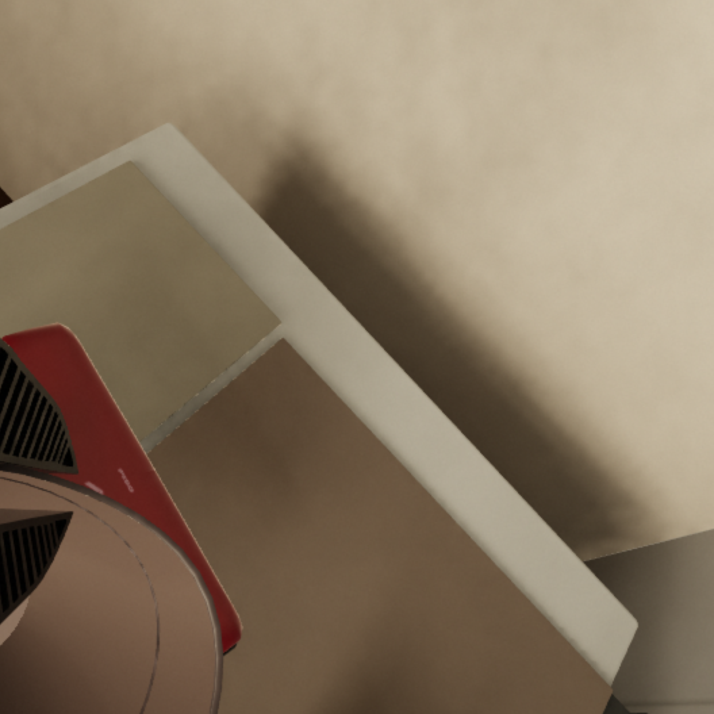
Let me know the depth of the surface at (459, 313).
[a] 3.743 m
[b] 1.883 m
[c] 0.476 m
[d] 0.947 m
[d]
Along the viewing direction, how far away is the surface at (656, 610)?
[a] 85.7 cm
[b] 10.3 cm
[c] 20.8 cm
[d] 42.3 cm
[a]
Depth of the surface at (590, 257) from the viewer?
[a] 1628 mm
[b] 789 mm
[b]
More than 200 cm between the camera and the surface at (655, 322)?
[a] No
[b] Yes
[a]
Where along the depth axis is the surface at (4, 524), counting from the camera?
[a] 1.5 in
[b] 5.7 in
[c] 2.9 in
[b]
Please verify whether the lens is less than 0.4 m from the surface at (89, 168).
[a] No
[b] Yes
[a]
